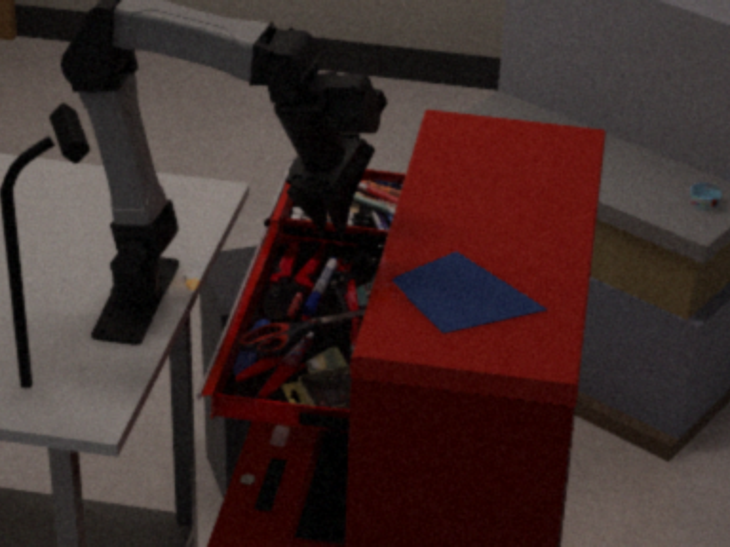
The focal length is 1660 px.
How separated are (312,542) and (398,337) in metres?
0.33

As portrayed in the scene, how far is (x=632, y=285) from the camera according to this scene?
331.1cm

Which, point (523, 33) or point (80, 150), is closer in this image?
point (80, 150)

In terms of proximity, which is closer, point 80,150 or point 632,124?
point 80,150

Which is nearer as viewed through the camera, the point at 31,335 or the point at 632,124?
the point at 31,335

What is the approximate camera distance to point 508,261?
2.10 m

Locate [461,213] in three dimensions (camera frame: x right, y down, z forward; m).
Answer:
(0.127, -0.079, 2.189)

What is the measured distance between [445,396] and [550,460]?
0.15 metres

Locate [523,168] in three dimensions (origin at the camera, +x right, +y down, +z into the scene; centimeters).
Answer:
(21.9, -14.6, 229.0)

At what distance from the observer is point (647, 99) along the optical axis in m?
3.37

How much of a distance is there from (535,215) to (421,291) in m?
0.24

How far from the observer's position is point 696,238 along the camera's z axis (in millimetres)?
3154

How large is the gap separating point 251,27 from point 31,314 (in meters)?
0.53

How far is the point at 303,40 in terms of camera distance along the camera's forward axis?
6.561ft

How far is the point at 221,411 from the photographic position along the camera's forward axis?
207.9cm

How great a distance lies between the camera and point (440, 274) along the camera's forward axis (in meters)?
2.07

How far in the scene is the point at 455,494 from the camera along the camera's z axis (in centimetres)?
202.4
